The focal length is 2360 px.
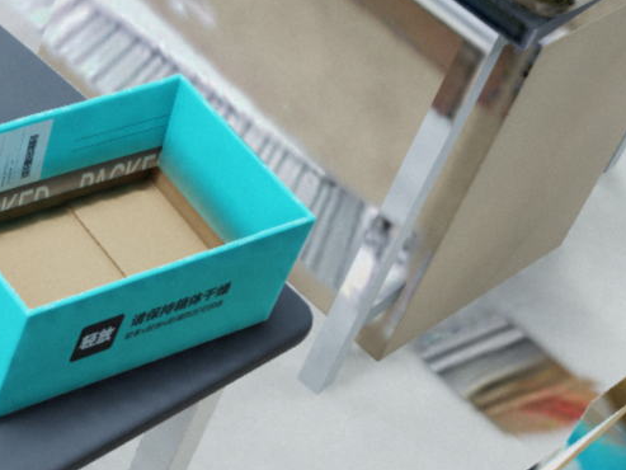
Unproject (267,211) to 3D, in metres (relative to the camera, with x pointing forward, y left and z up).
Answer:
(2.327, 0.045, 0.023)

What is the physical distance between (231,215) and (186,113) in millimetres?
113

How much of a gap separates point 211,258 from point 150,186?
27.3 cm

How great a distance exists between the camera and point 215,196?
2.380 metres

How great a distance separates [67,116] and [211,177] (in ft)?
0.566

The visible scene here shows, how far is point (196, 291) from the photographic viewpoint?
2.234m

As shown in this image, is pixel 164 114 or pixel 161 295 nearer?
pixel 161 295

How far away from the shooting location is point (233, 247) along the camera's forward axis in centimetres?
221.8

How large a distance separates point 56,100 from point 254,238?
1.259 ft

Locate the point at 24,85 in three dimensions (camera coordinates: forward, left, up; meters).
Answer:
(2.516, 0.308, 0.159)

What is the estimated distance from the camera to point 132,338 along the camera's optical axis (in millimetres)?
2221

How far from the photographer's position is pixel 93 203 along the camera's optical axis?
2.409 metres

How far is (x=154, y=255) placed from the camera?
2.384m

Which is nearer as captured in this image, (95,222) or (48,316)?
(48,316)

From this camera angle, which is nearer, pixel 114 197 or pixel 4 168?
pixel 4 168

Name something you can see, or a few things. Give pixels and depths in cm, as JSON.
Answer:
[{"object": "turquoise shoebox", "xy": [118, 273], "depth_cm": 235.3}]

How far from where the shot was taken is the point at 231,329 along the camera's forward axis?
234.3 cm

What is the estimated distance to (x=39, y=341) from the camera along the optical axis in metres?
2.109
